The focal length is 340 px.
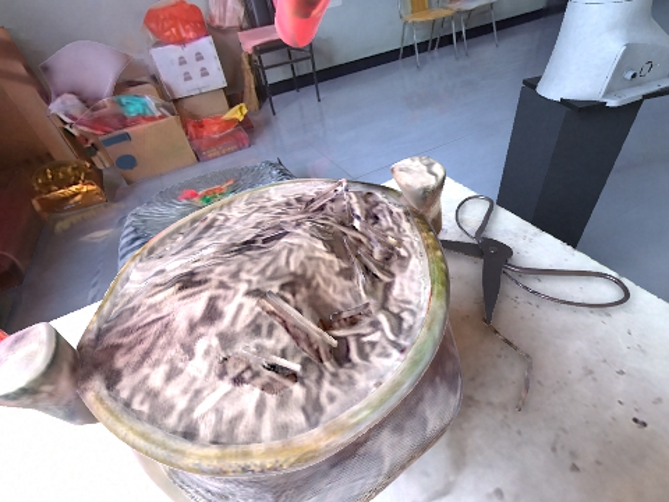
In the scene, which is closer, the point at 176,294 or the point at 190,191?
the point at 176,294

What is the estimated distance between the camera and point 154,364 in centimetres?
13.3

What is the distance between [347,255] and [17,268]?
5.479 ft

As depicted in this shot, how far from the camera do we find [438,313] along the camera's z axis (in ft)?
0.44

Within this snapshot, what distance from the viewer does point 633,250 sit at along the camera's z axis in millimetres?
986

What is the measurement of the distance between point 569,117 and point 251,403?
701 mm

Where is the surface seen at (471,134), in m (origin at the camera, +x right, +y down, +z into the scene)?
(0.686, -0.581, 1.692)

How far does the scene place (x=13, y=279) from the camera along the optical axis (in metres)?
1.26

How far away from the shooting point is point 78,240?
146.9 cm

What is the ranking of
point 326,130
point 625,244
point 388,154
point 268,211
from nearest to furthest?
point 268,211 → point 625,244 → point 388,154 → point 326,130

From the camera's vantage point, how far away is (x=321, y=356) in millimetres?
131

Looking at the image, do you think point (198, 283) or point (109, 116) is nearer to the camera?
point (198, 283)

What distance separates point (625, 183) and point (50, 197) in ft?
8.02

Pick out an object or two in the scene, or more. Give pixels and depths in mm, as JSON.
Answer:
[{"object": "incense burner", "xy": [286, 286], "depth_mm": 140}, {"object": "chair", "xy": [269, 43], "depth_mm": 2083}, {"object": "red bag", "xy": [204, 131], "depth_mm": 1997}, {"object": "white box", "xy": [194, 57], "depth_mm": 1947}]

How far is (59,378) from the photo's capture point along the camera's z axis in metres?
0.13

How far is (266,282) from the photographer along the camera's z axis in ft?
0.46

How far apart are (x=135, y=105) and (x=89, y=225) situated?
665 millimetres

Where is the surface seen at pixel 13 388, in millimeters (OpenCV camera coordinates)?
(-110, 47, 115)
